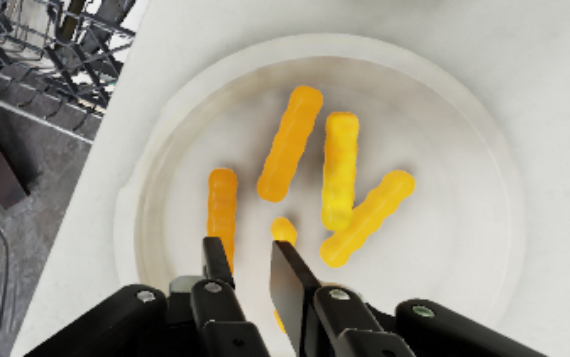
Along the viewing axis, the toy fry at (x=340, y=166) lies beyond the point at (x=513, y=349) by 3.5 inches.
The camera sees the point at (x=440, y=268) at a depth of 9.7 inches.
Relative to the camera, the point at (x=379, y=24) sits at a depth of 8.3 inches.
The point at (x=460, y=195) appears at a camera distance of 9.2 inches.
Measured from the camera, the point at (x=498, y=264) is 9.2 inches away.
